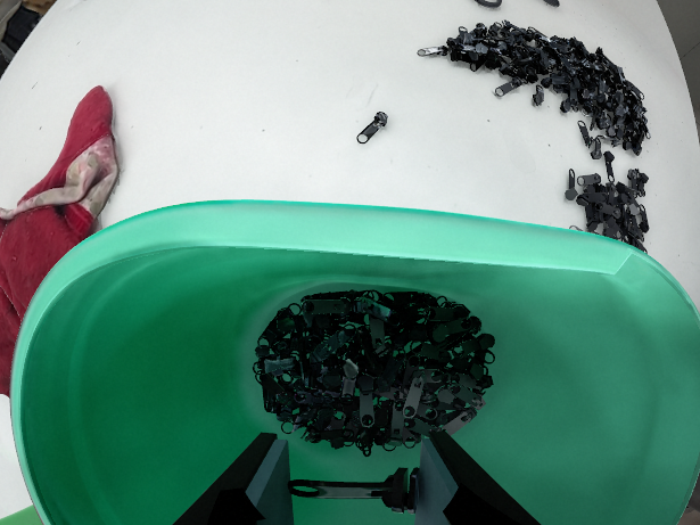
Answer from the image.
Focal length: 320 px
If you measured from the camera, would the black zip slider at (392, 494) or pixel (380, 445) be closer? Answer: black zip slider at (392, 494)
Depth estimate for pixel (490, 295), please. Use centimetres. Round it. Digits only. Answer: 16
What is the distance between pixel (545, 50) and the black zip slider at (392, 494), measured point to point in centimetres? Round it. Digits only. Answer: 39
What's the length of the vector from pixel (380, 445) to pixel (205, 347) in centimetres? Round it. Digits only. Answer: 14
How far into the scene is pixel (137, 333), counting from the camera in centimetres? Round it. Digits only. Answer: 9
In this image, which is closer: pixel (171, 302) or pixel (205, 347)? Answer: pixel (171, 302)
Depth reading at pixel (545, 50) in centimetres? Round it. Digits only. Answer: 25
